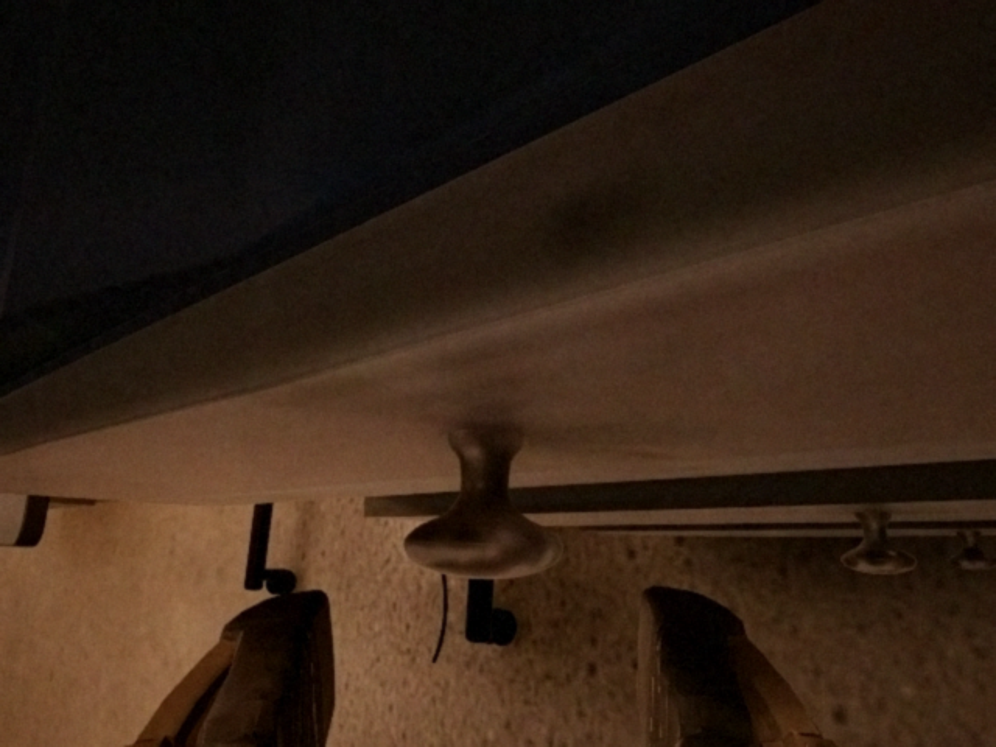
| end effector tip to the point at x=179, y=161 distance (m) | 0.332 |
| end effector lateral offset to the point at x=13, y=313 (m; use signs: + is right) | -0.206 |
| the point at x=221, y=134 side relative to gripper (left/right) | left |
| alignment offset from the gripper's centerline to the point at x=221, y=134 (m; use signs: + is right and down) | -0.151, -0.123 |
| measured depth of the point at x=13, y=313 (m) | 0.297 |
